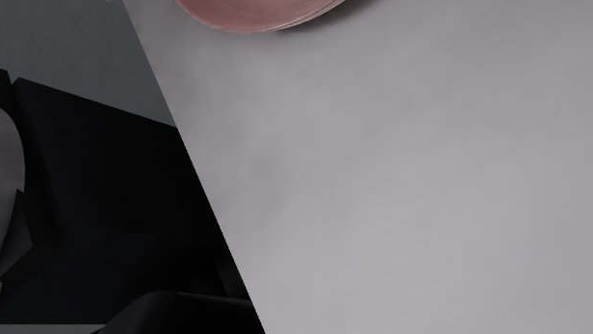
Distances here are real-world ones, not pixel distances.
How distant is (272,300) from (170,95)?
0.506ft

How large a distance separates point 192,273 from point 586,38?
17.00 inches

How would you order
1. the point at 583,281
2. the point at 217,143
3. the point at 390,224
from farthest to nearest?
1. the point at 217,143
2. the point at 390,224
3. the point at 583,281

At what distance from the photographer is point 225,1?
42.9 cm

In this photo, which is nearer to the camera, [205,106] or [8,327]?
[205,106]

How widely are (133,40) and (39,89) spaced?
1.123 meters

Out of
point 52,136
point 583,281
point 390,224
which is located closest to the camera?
point 583,281

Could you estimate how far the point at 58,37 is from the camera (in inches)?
71.83

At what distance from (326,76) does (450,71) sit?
0.236 ft

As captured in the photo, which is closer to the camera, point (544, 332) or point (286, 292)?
point (544, 332)

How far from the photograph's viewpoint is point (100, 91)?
1.688m

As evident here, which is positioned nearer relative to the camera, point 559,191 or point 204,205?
point 559,191

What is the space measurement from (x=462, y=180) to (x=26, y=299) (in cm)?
38.5

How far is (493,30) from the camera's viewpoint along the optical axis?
0.335 m

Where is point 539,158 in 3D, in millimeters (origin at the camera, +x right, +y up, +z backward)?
(107, 4, -311)

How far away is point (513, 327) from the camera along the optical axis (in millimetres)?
305

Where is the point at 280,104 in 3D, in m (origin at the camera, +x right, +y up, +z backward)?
(-0.009, 0.036, -0.400)

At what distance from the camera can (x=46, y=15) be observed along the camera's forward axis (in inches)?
73.69

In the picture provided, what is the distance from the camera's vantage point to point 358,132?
1.205 ft

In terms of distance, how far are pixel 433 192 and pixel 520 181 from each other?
4.2cm

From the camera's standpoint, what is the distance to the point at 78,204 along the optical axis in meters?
0.518

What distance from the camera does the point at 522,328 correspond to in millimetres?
302

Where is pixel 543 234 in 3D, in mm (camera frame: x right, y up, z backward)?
(106, -29, -305)
